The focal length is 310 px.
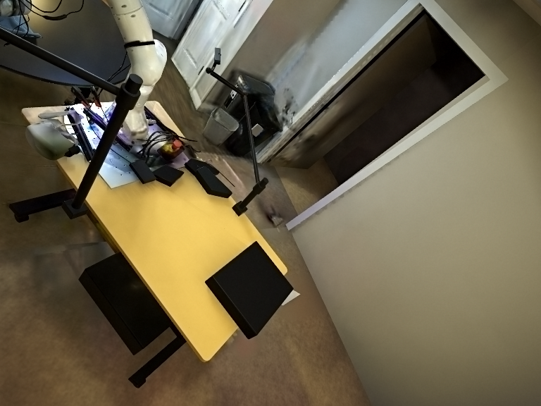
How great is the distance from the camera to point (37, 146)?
3.730 feet

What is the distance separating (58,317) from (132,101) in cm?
135.2

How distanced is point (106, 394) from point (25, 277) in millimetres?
712

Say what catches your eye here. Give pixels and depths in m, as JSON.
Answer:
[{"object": "stop button", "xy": [168, 154], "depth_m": 1.541}, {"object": "small grey bin", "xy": [215, 129], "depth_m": 3.036}]

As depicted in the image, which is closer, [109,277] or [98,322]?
[109,277]

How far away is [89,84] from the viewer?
155.8 cm

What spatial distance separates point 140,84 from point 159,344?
1.555 meters

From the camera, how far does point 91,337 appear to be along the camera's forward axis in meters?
1.626

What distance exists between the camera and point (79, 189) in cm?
103.7

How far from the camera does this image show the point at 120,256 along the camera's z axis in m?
1.667

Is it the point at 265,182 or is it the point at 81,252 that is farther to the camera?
the point at 81,252

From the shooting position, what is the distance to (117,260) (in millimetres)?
1645

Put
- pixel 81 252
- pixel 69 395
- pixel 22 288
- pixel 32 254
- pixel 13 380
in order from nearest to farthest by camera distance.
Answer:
pixel 13 380, pixel 69 395, pixel 22 288, pixel 32 254, pixel 81 252

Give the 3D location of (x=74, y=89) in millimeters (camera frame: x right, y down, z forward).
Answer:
(-870, -501, 1391)

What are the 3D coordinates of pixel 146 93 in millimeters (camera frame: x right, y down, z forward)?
(-527, -467, 1338)

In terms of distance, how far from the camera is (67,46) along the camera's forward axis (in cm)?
160.8

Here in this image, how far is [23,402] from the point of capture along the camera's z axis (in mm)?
1340

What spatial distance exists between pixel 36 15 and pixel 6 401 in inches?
70.92
